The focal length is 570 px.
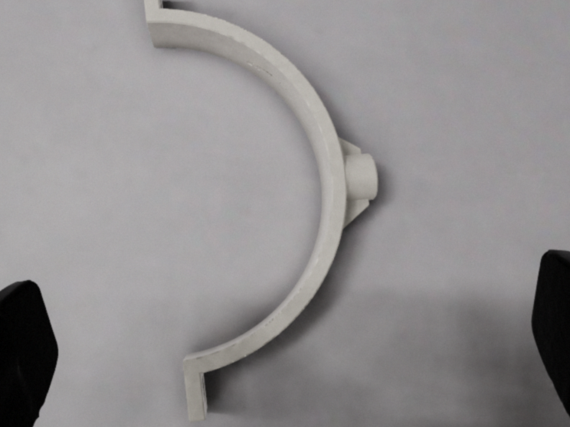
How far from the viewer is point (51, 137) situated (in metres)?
0.201

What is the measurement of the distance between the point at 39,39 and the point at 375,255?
143 millimetres

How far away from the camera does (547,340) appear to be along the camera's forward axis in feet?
0.383

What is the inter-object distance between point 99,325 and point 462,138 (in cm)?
14.7

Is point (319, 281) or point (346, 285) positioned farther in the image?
point (346, 285)

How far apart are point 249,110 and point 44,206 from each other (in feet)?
0.260

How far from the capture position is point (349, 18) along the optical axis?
21.9cm

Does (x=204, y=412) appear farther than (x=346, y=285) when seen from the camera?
No

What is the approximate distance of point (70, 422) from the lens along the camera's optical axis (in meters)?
0.188

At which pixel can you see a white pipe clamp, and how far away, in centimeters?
[347, 168], 19.1 centimeters

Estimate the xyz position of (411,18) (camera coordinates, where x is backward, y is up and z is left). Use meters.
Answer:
(-0.221, 0.075, -0.049)

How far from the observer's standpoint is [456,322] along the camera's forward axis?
206 mm

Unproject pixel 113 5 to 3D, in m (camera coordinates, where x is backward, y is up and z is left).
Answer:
(-0.210, 0.076, 0.063)

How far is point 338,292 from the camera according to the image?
20.3cm

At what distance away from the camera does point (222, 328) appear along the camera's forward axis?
7.78 inches

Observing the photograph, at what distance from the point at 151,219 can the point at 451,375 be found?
0.392ft

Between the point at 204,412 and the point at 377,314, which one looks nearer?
the point at 204,412

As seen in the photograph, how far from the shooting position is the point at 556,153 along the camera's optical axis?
220 mm
